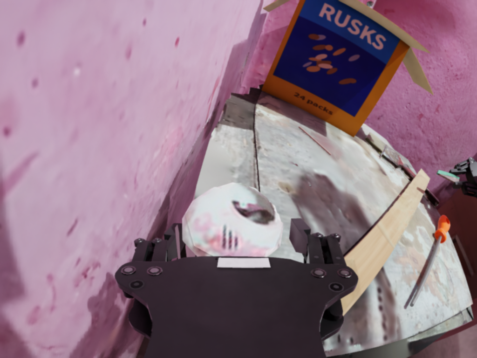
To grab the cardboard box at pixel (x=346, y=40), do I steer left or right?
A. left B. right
B

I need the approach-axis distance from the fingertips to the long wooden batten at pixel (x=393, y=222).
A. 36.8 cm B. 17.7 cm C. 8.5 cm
C

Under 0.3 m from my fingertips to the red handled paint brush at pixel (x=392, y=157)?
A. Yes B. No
B

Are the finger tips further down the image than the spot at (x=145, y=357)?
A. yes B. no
B

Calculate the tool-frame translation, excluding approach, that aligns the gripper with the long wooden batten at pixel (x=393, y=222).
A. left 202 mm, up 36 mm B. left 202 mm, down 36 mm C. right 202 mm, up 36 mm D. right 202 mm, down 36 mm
D

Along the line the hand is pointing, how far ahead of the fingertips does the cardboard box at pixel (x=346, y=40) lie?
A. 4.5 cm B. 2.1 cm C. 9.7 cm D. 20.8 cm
D

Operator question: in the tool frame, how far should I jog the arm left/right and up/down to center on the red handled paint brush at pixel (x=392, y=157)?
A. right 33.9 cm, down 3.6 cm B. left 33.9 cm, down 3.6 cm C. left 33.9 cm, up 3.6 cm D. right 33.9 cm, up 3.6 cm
D

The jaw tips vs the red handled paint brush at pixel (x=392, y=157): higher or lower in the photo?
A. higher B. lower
B

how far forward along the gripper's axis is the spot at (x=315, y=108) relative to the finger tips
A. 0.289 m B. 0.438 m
A

